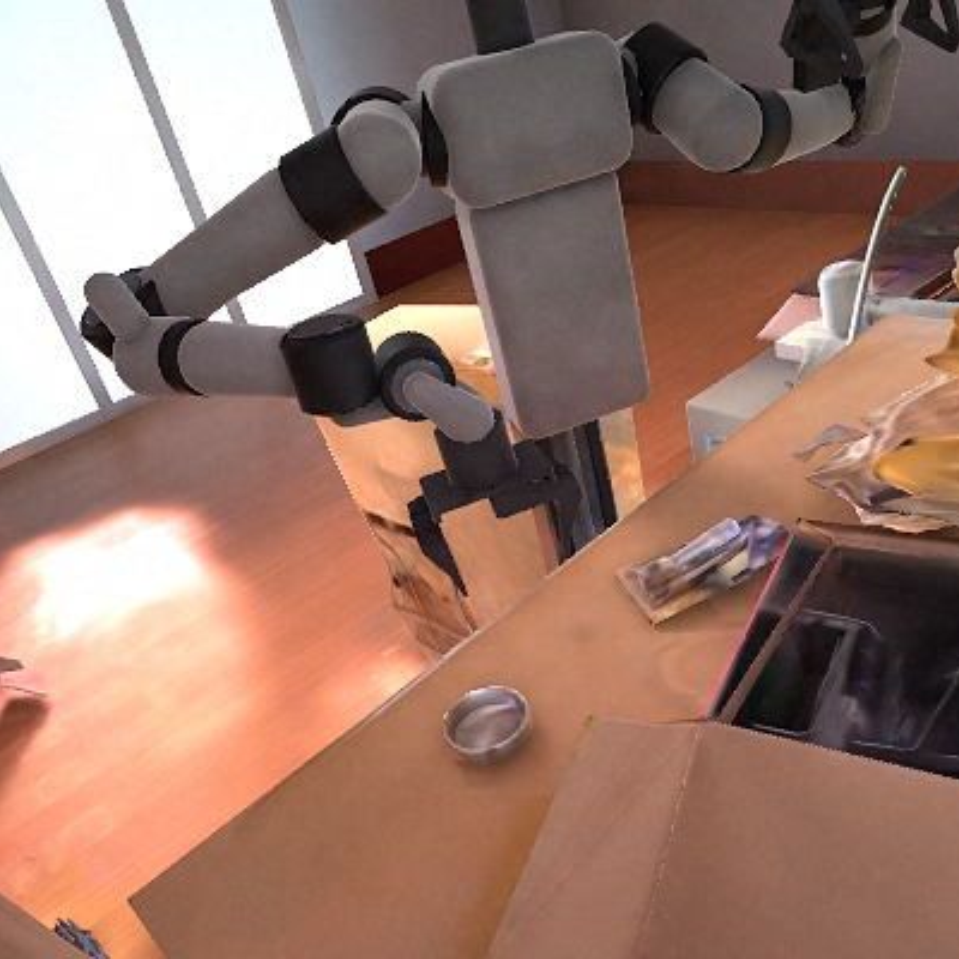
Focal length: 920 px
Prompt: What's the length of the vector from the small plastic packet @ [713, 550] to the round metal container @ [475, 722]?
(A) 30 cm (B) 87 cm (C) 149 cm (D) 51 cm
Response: (A) 30 cm

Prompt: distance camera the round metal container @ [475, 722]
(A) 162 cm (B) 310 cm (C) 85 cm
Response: (C) 85 cm

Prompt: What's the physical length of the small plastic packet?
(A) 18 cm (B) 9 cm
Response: (A) 18 cm

